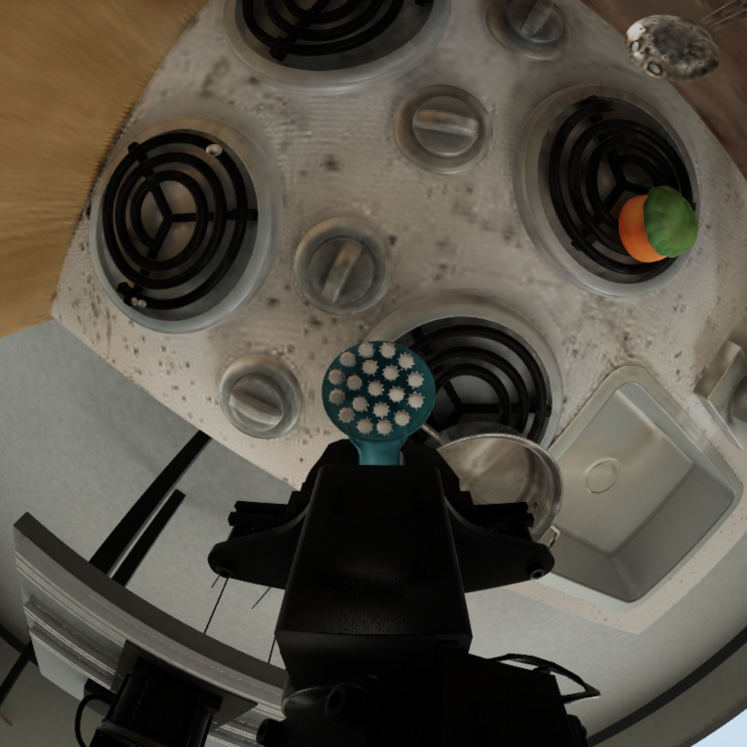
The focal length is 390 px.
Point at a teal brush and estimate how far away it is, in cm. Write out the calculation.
Pixel: (358, 386)
Endpoints: (326, 370), (419, 427)
Size in pixels = √((419 − 326)² + (427 − 370)²) = 109 px
True size ≈ 3.9 cm
Distance = focal length × true size / size in pixels = 390 × 3.9 / 109 = 14.0 cm
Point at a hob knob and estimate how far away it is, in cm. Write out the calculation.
Pixel: (256, 404)
Endpoints: (237, 381), (278, 423)
Size in pixels = √((278 − 237)² + (423 − 381)²) = 59 px
True size ≈ 3.5 cm
Distance = focal length × true size / size in pixels = 390 × 3.5 / 59 = 23.1 cm
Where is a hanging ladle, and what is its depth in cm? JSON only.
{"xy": [706, 69], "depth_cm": 10.1}
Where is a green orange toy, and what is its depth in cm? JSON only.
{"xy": [651, 234], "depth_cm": 14.9}
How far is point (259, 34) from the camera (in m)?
0.15
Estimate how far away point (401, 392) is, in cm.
12.6
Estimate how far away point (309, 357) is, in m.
0.23
